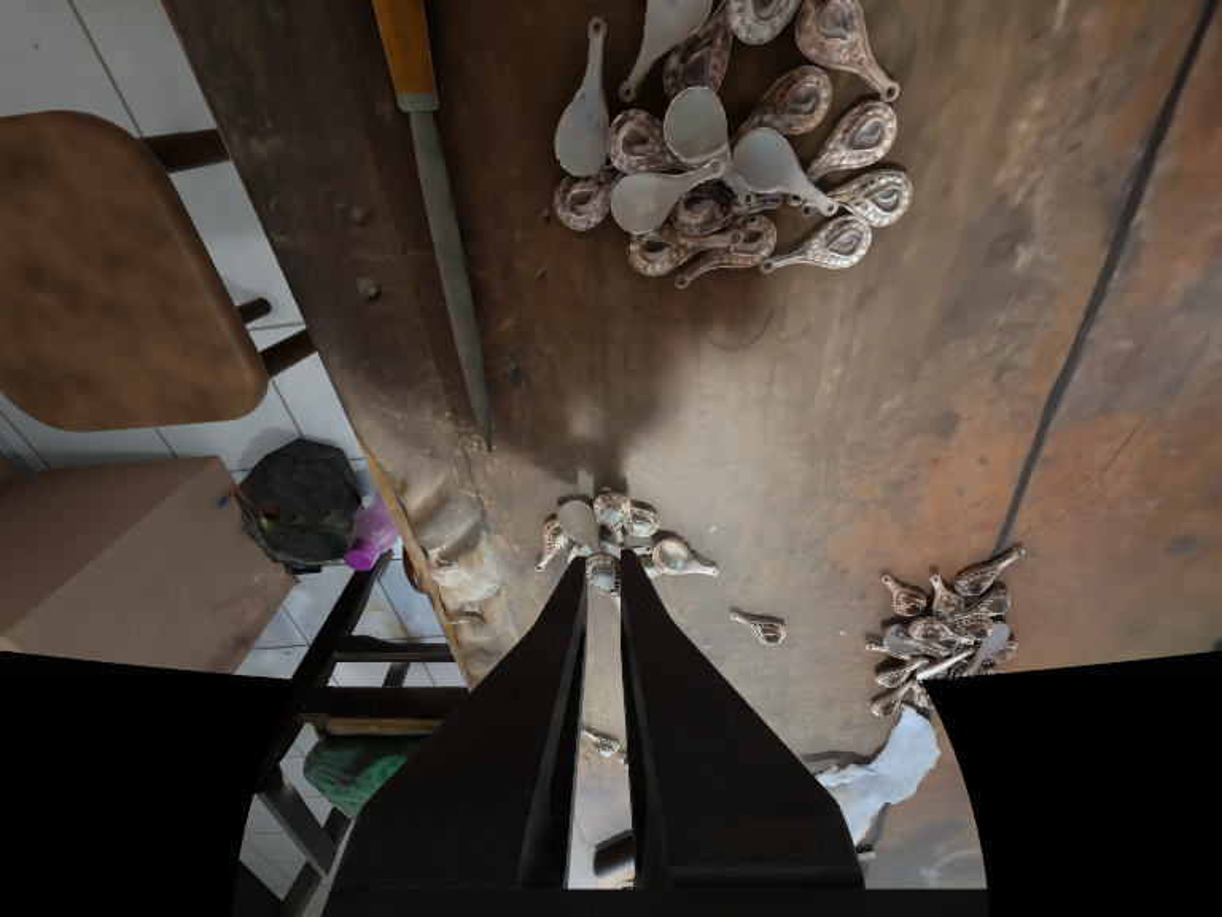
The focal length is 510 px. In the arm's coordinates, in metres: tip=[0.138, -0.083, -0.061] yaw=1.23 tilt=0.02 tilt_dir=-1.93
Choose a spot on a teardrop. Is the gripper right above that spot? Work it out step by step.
Teardrop: pixel (825, 250)
Going straight down, the gripper lands at: (605, 519)
Gap right in the image ≈ 0.047 m
Gap up in the image ≈ 0.072 m
Image right, in the arm's axes = (cos(yaw), sin(yaw)) = (cos(1.23), sin(1.23)) = (0.334, 0.942)
Image up, in the arm's axes = (-sin(yaw), cos(yaw)) = (-0.942, 0.334)
Move = gap right · image right + gap up · image up = 0.047 · (0.334, 0.942) + 0.072 · (-0.942, 0.334) = (-0.052, 0.068) m
Target = tip + move = (0.138, -0.083) + (-0.052, 0.068) = (0.086, -0.015) m
Length of the move = √((-0.052)² + 0.068²) = 0.086 m
Lined up (within 0.02 m)? 0.086 ≥ 0.02, so no
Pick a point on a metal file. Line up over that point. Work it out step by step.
Metal file: pixel (406, 29)
Going straight down, the gripper lands at: (605, 519)
Gap right in the image ≈ -0.032 m
Gap up in the image ≈ 0.108 m
Image right, in the arm's axes = (cos(yaw), sin(yaw)) = (cos(1.23), sin(1.23)) = (0.334, 0.942)
Image up, in the arm's axes = (-sin(yaw), cos(yaw)) = (-0.942, 0.334)
Move = gap right · image right + gap up · image up = -0.032 · (0.334, 0.942) + 0.108 · (-0.942, 0.334) = (-0.112, 0.006) m
Target = tip + move = (0.138, -0.083) + (-0.112, 0.006) = (0.026, -0.077) m
Length of the move = √((-0.112)² + 0.006²) = 0.112 m
Lined up before the move (within 0.02 m)? 0.112 ≥ 0.02, so no
